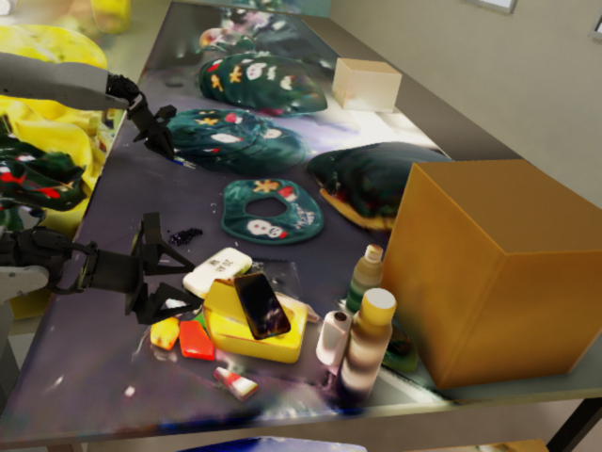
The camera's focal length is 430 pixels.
[request] What's the depth of the yellow container seen at (218, 319) in this frame?
[reply] 763 mm
[request] Report the depth value at point (453, 189).
[reply] 725 mm
[request] How much further from the camera does point (254, 138) appear to be than point (290, 192)?
[reply] 222 mm
[request] From the camera, how far is point (403, 333)?
[reply] 767 mm
